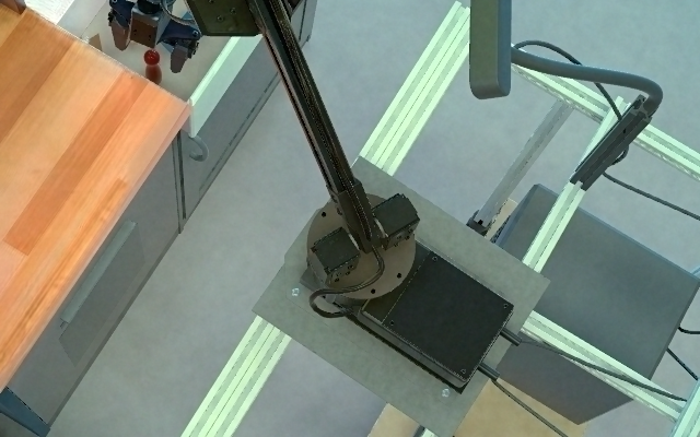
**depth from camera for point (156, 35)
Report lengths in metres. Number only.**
1.39

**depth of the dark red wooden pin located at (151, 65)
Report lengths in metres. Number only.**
1.47

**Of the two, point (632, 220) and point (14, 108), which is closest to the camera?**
point (14, 108)

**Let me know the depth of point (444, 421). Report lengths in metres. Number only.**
1.30

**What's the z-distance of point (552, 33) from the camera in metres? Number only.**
2.09

